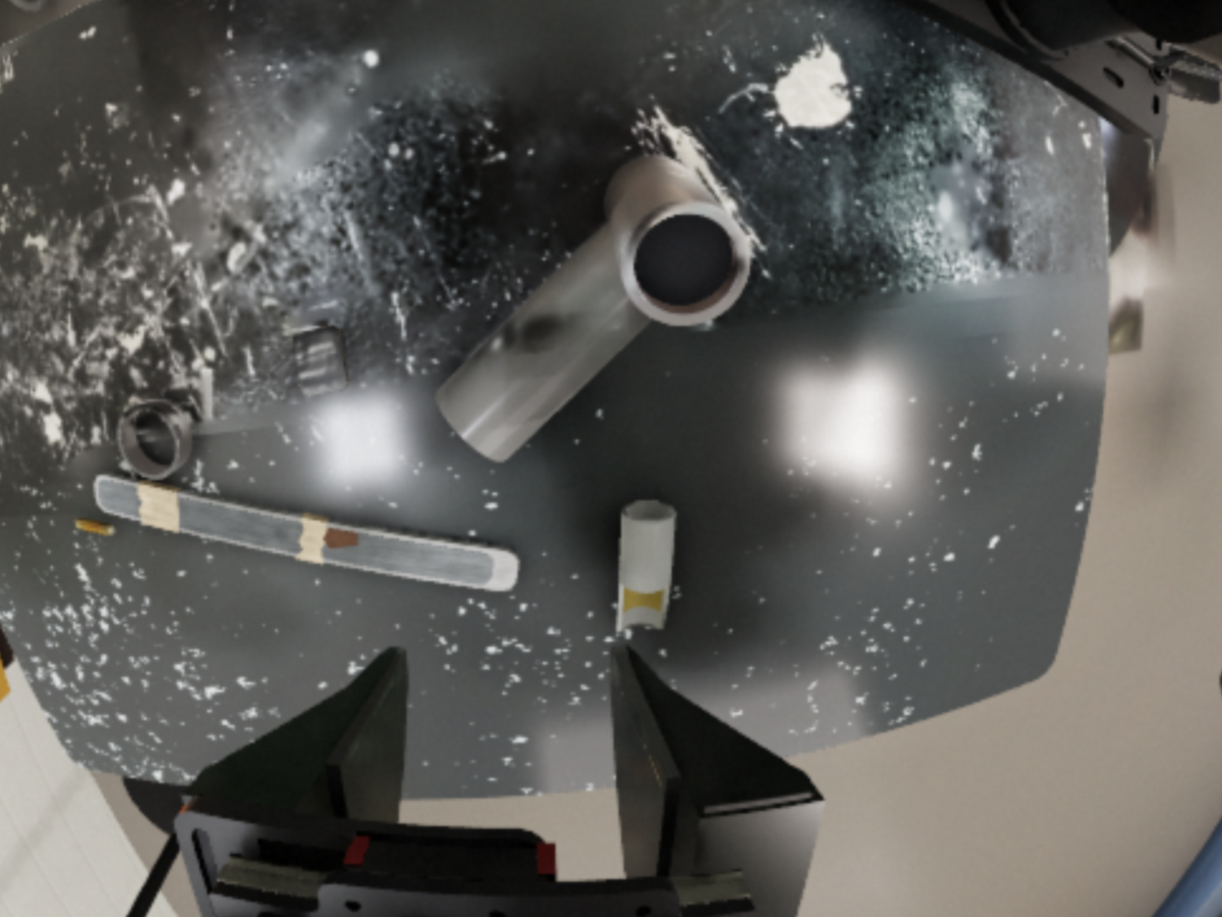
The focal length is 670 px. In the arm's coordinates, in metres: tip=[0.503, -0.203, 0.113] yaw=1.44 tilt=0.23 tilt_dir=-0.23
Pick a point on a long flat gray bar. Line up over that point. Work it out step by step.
Long flat gray bar: at (175, 514)
Spot straight below the gripper: (521, 529)
Offset right in the image ~ -0.154 m
Offset up in the image ~ 0.003 m
Image right, in the arm's axes = (cos(yaw), sin(yaw)) = (cos(1.44), sin(1.44)) = (0.130, 0.991)
Image up, in the arm's axes = (-sin(yaw), cos(yaw)) = (-0.991, 0.130)
Move = offset right * image right + offset up * image up = -0.154 * (0.130, 0.991) + 0.003 * (-0.991, 0.130) = (-0.023, -0.152) m
New position = tip + move = (0.503, -0.203) + (-0.023, -0.152) = (0.480, -0.355) m
Distance to move = sqrt((-0.023)**2 + (-0.152)**2) = 0.154 m
Already lined up (within 0.02 m)? 0.154 >= 0.02, so no
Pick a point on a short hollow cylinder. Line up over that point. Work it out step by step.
Short hollow cylinder: at (637, 544)
Spot straight below the gripper: (521, 529)
Offset right in the image ~ 0.044 m
Offset up in the image ~ 0.004 m
Image right, in the arm's axes = (cos(yaw), sin(yaw)) = (cos(1.44), sin(1.44)) = (0.130, 0.991)
Image up, in the arm's axes = (-sin(yaw), cos(yaw)) = (-0.991, 0.130)
Move = offset right * image right + offset up * image up = 0.044 * (0.130, 0.991) + 0.004 * (-0.991, 0.130) = (0.002, 0.044) m
New position = tip + move = (0.503, -0.203) + (0.002, 0.044) = (0.505, -0.159) m
Distance to move = sqrt(0.002**2 + 0.044**2) = 0.044 m
Already lined up (within 0.02 m)? 0.044 >= 0.02, so no
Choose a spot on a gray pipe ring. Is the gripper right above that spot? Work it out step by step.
Gray pipe ring: at (135, 463)
Spot straight below the gripper: (521, 529)
Offset right in the image ~ -0.168 m
Offset up in the image ~ 0.027 m
Image right, in the arm's axes = (cos(yaw), sin(yaw)) = (cos(1.44), sin(1.44)) = (0.130, 0.991)
Image up, in the arm's axes = (-sin(yaw), cos(yaw)) = (-0.991, 0.130)
Move = offset right * image right + offset up * image up = -0.168 * (0.130, 0.991) + 0.027 * (-0.991, 0.130) = (-0.049, -0.163) m
New position = tip + move = (0.503, -0.203) + (-0.049, -0.163) = (0.454, -0.366) m
Distance to move = sqrt((-0.049)**2 + (-0.163)**2) = 0.170 m
Lined up (within 0.02 m)? 0.170 >= 0.02, so no
